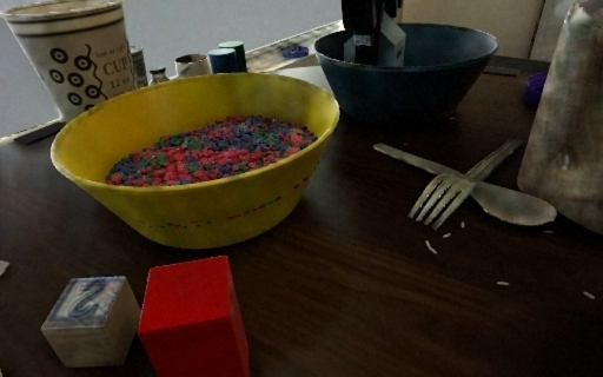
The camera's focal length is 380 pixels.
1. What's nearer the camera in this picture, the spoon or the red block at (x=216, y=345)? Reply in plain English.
Depth-wise, of the spoon and the red block at (x=216, y=345), the nearer is the red block.
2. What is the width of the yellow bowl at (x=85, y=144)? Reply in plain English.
The yellow bowl at (x=85, y=144) has a width of 14.7 cm.
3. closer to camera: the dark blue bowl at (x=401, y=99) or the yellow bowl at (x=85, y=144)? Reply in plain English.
Of the dark blue bowl at (x=401, y=99) and the yellow bowl at (x=85, y=144), the camera is closer to the yellow bowl.
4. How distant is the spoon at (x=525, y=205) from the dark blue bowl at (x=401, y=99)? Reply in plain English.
In the real scene, the dark blue bowl at (x=401, y=99) and the spoon at (x=525, y=205) are separated by 13.6 cm, point to point.
